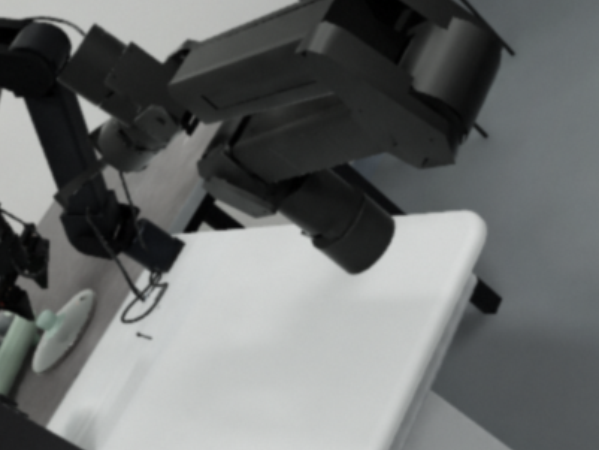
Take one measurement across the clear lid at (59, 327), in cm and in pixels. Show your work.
True span ≈ 15.1 cm
Edges: (31, 366), (89, 288)
Apparent span = √((89 − 31)² + (366 − 288)²) = 97 px
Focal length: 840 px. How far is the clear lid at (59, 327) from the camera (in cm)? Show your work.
Distance from the camera = focal length × true span / apparent span = 840 × 15.1 / 97 = 130.8 cm
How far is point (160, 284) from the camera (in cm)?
115.5
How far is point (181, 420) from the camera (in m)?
0.87
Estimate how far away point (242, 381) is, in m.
0.82
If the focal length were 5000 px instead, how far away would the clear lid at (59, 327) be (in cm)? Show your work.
Distance from the camera = focal length × true span / apparent span = 5000 × 15.1 / 97 = 778.4 cm
